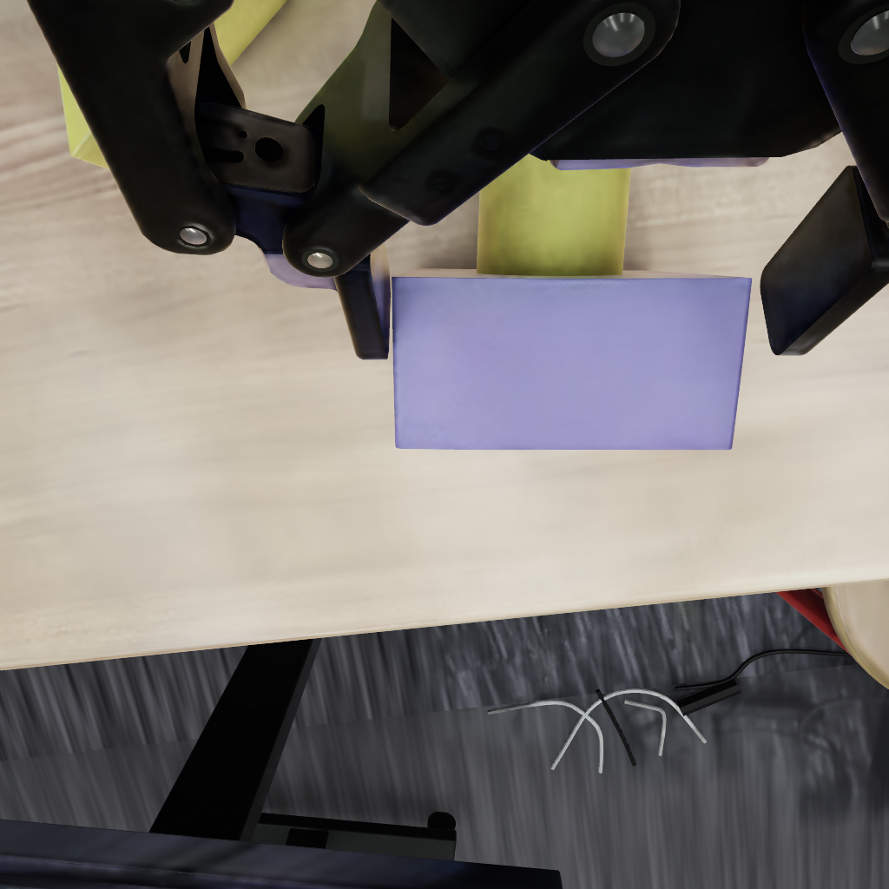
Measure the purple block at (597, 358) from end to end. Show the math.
Physical span ≈ 7.4 cm
Endpoints: (393, 358), (742, 358)
Apparent span = 742 − 393 = 349 px
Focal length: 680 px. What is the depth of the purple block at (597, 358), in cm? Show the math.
Distance = focal length × physical span ÷ apparent span = 680 × 7.4 ÷ 349 = 14.4 cm
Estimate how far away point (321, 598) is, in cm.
24.5
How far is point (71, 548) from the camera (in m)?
0.241
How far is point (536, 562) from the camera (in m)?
0.240
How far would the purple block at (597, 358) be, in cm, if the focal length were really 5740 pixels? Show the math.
Distance = focal length × physical span ÷ apparent span = 5740 × 7.4 ÷ 349 = 121.7 cm
